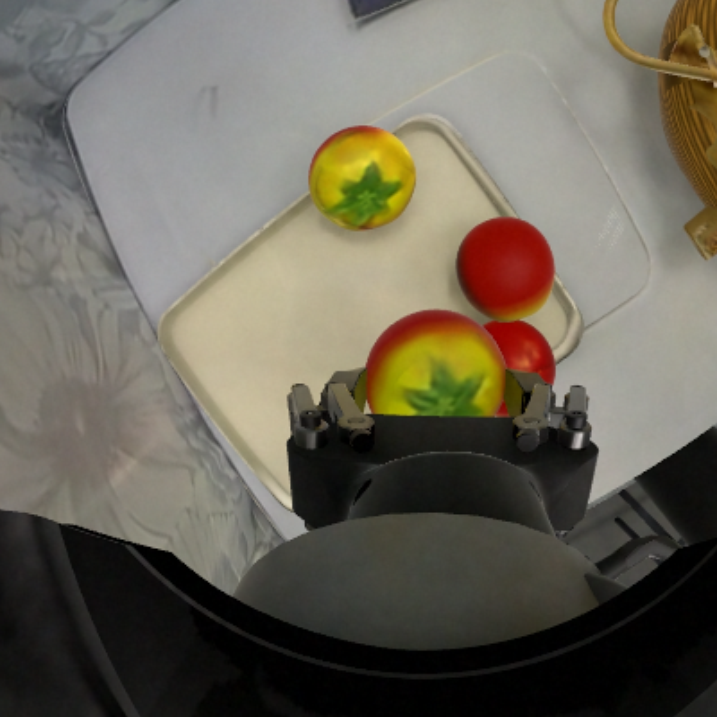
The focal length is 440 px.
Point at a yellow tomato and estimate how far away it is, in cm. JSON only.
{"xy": [377, 180], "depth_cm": 26.9}
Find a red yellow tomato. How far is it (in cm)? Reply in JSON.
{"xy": [504, 271], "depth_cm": 26.3}
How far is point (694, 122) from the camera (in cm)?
23.1
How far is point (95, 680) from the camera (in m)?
0.012
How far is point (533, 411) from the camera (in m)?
0.131
